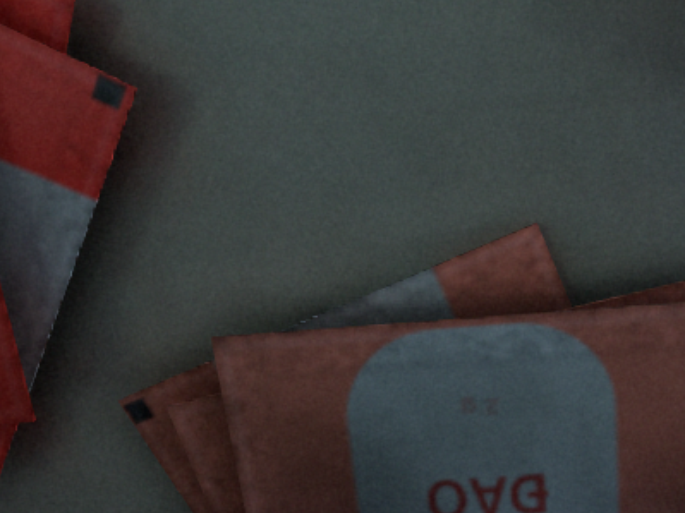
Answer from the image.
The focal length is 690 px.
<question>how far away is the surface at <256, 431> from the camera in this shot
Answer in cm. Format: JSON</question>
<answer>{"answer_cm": 9.1}</answer>
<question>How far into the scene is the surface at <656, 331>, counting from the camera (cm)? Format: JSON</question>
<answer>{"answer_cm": 7.9}</answer>
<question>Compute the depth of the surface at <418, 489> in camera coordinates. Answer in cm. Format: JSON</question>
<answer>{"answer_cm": 8.9}</answer>
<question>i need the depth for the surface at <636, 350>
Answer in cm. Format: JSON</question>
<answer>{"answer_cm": 8.0}</answer>
